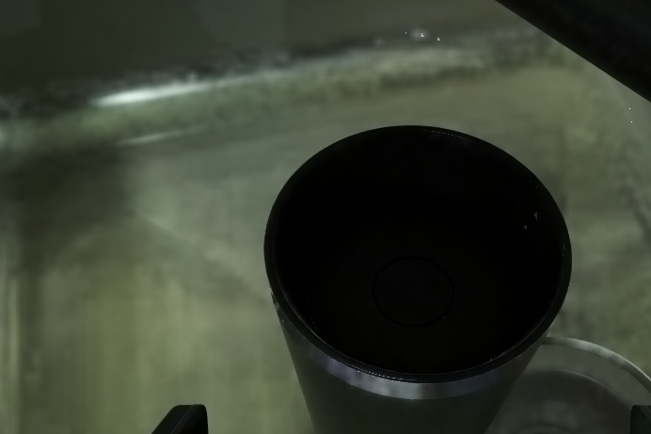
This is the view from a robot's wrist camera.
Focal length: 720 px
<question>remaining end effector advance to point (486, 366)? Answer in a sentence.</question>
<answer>The approach-axis offset between the TCP and point (486, 366) is 2.5 cm.</answer>
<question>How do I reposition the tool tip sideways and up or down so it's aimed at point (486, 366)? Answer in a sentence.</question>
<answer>In the plane perpendicular to the gripper's axis, the tool must move to align with point (486, 366) by 1.7 cm to the right and 0.4 cm up.</answer>
